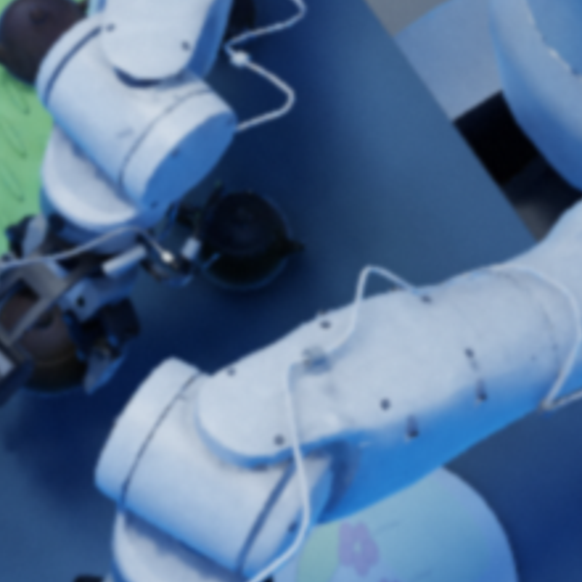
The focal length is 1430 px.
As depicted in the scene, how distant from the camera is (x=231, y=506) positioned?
0.677 meters

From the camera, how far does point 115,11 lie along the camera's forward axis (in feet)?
2.605

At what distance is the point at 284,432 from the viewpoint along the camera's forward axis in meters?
0.676

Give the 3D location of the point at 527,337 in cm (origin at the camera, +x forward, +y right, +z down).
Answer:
(76.7, 12.7, 2.5)

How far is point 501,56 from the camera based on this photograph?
3.572ft

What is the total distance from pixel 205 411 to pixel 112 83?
21.6 cm

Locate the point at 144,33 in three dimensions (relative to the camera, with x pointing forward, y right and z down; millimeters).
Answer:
(786, -81, -143)

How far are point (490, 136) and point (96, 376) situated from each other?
78.3cm

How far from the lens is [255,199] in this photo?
1088 millimetres

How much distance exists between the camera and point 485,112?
5.234 feet

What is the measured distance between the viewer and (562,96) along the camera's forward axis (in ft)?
3.361

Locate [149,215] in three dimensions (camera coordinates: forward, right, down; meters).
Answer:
(0.853, -0.084, -0.045)

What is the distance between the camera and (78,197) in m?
0.852

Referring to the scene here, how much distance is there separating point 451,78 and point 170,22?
85.3cm

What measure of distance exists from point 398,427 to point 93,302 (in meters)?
0.286

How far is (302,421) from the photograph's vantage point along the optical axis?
68.1cm
